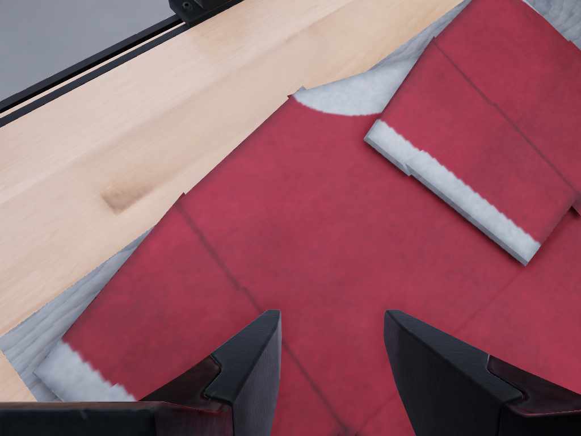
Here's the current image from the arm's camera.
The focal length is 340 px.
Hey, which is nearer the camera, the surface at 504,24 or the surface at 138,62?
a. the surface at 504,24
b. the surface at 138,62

a

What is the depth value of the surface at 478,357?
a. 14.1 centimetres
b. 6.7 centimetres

b

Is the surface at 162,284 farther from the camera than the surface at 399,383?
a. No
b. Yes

b

